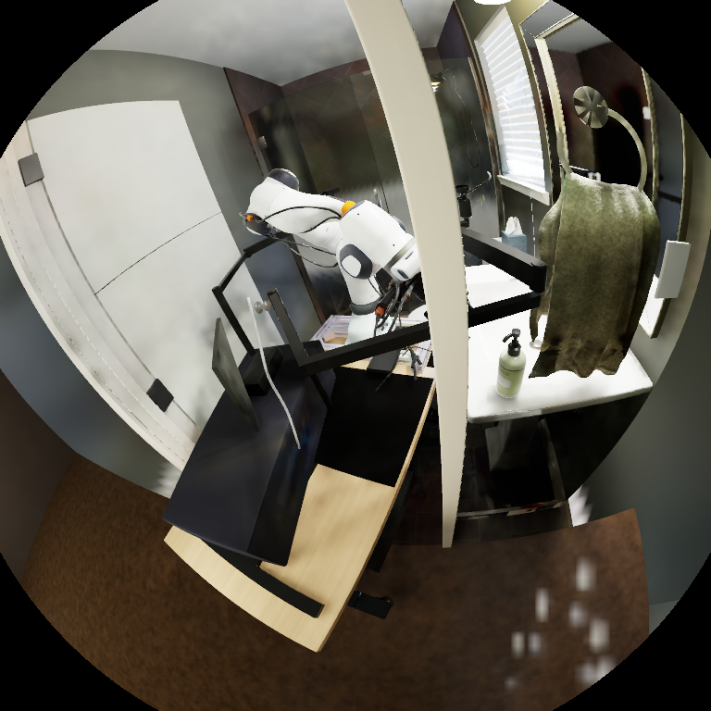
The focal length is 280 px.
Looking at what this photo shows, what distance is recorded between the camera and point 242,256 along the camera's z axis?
1050 millimetres

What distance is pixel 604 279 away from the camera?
1.087ft

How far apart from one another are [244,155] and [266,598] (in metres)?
2.094

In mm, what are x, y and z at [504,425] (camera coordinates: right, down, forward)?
(709, 334, 1180)

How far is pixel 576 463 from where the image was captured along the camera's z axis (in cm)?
87.6

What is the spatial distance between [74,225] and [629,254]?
1.228m

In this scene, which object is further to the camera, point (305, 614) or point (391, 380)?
point (391, 380)

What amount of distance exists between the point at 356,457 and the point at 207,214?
110.3 cm

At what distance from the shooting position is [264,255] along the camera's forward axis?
61.92 inches

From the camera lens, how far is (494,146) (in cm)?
122.4

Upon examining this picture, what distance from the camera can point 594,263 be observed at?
0.323 metres

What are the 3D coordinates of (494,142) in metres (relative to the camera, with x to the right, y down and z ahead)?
(0.842, -1.289, 1.197)

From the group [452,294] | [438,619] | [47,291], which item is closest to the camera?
[452,294]

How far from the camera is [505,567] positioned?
2.837 ft

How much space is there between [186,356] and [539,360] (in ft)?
3.398

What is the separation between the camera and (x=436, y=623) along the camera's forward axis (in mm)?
767

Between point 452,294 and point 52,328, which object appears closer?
point 452,294
